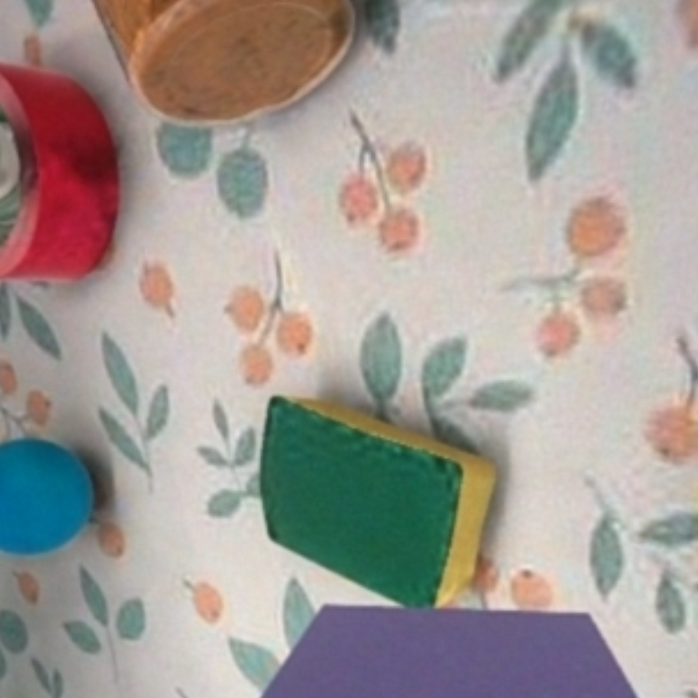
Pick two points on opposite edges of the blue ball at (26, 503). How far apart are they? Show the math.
Actual size ≈ 6.0 cm
Opposite edges: (26, 438), (26, 554)
Apparent size = 554 - 438 = 116 px
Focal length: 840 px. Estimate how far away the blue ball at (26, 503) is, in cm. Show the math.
Depth = focal length × actual size / apparent size = 840 × 6.0 / 116 = 43.4 cm
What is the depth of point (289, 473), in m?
0.351
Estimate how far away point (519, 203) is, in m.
0.305
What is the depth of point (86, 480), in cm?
45.4
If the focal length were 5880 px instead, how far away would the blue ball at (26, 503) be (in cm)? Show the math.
Depth = focal length × actual size / apparent size = 5880 × 6.0 / 116 = 304.1 cm
